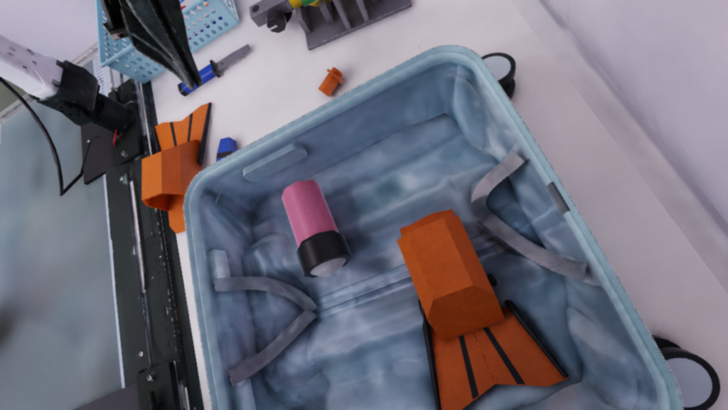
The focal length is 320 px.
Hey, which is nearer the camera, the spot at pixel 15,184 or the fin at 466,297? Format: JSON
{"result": "fin at 466,297"}
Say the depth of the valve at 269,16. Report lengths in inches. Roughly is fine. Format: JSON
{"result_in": 22}
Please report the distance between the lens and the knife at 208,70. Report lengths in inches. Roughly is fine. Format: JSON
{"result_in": 25}
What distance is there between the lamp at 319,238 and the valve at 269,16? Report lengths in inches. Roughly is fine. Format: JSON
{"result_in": 16}
